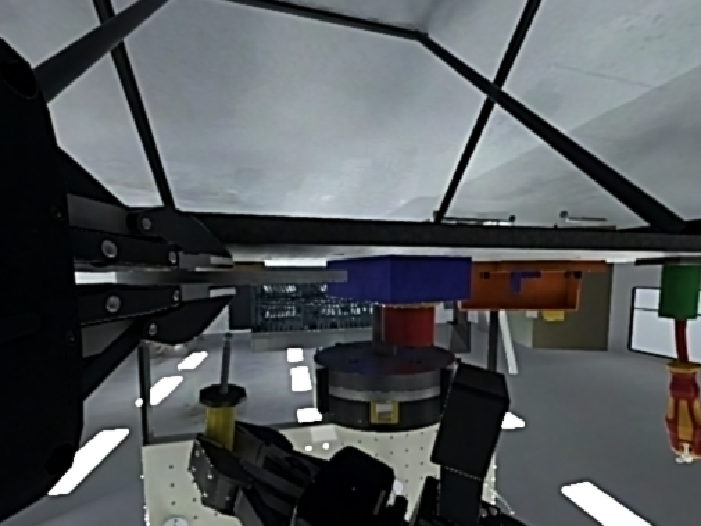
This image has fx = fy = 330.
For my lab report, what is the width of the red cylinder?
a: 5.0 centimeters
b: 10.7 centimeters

a

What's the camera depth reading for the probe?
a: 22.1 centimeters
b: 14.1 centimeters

a

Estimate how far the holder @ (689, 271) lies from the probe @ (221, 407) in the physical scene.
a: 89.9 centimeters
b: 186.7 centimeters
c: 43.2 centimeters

c

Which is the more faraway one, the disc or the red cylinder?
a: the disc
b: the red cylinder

b

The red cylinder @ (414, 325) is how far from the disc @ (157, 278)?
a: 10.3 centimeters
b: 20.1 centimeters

b

